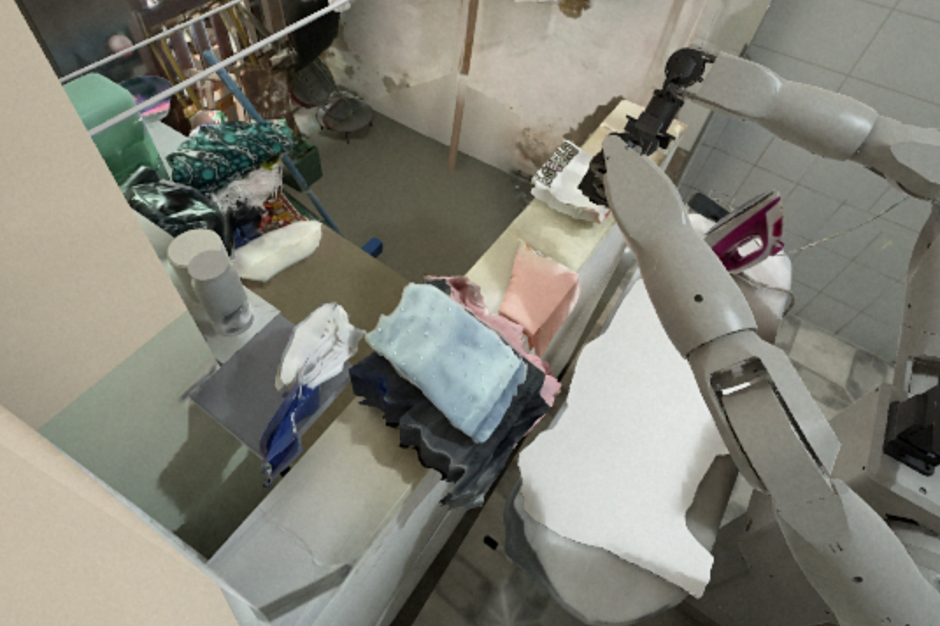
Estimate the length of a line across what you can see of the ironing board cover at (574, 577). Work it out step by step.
True size: about 11.7 cm
Edges: (557, 602), (596, 547)
Size in pixels = sqrt((596 - 557)^2 + (602 - 547)^2) = 67 px
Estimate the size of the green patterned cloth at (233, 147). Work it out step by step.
True size: about 37.7 cm
Edges: (172, 180), (285, 119)
Size in pixels = sqrt((285 - 172)^2 + (180 - 119)^2) = 128 px
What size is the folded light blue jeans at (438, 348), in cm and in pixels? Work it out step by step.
True size: about 19.0 cm
Edges: (394, 310), (508, 408)
Size in pixels = sqrt((508 - 394)^2 + (408 - 310)^2) = 150 px
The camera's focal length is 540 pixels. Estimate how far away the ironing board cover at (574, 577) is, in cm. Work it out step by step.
Distance from the camera = focal length * true size / size in pixels = 540 * 11.7 / 67 = 94.3 cm
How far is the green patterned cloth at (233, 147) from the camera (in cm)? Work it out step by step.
Distance from the camera = focal length * true size / size in pixels = 540 * 37.7 / 128 = 159.0 cm
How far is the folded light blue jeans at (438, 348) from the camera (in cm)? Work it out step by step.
Distance from the camera = focal length * true size / size in pixels = 540 * 19.0 / 150 = 68.4 cm
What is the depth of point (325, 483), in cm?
73.3
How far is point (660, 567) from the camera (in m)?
0.979
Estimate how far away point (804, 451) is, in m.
0.564
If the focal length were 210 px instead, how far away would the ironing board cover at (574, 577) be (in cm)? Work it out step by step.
Distance from the camera = focal length * true size / size in pixels = 210 * 11.7 / 67 = 36.7 cm
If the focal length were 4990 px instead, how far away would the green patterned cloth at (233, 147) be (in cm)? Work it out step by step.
Distance from the camera = focal length * true size / size in pixels = 4990 * 37.7 / 128 = 1469.7 cm
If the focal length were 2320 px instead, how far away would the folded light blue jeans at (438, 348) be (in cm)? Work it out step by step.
Distance from the camera = focal length * true size / size in pixels = 2320 * 19.0 / 150 = 293.9 cm
